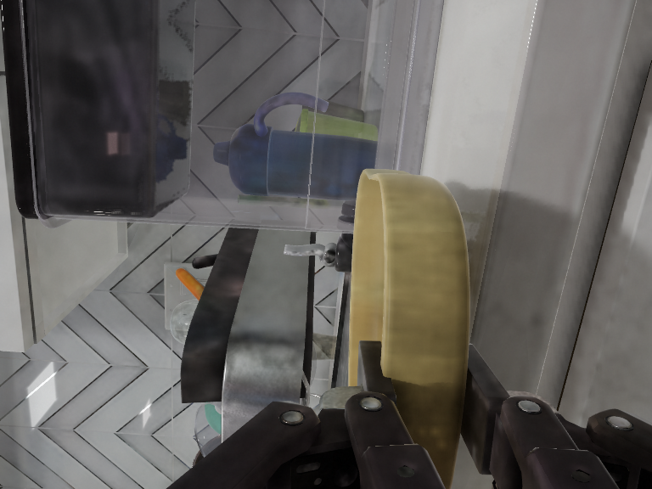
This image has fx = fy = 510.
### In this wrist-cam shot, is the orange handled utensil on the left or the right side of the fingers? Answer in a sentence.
In the photo, the orange handled utensil is found to the left of the gripper.

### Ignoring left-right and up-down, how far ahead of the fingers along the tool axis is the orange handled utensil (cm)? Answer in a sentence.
Looking down the gripper's axis, the fingertips are behind the orange handled utensil by 33.5 cm.

